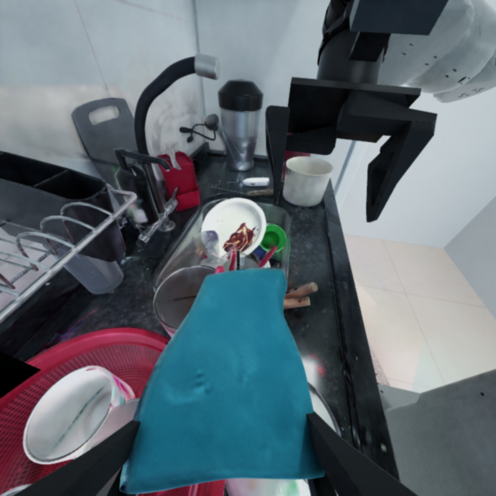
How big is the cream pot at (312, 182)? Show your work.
Physical size ≈ 13.9 cm
Edges: (284, 179), (327, 184)
Apparent size = √((327 - 284)² + (184 - 179)²) = 43 px
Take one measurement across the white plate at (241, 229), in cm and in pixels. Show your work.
Physical size ≈ 22.4 cm
Edges: (201, 228), (265, 228)
Apparent size = 265 - 201 = 64 px
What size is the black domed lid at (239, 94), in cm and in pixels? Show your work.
Physical size ≈ 16.7 cm
Edges: (217, 94), (263, 94)
Apparent size = 263 - 217 = 46 px
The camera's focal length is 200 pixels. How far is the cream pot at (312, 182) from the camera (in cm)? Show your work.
Distance = focal length · physical size / apparent size = 200 · 13.9 / 43 = 64.7 cm
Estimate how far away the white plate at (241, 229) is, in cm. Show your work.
Distance = focal length · physical size / apparent size = 200 · 22.4 / 64 = 70.0 cm
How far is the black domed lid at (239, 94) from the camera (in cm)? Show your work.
Distance = focal length · physical size / apparent size = 200 · 16.7 / 46 = 72.6 cm
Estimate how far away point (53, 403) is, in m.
0.229
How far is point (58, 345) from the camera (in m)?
0.253
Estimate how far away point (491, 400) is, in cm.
25.2
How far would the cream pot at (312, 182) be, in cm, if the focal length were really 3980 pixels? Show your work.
Distance = focal length · physical size / apparent size = 3980 · 13.9 / 43 = 1286.6 cm
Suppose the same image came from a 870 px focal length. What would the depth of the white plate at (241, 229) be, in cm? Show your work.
Distance = focal length · physical size / apparent size = 870 · 22.4 / 64 = 304.5 cm
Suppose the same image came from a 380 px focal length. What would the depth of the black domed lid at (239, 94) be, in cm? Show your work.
Distance = focal length · physical size / apparent size = 380 · 16.7 / 46 = 138.0 cm
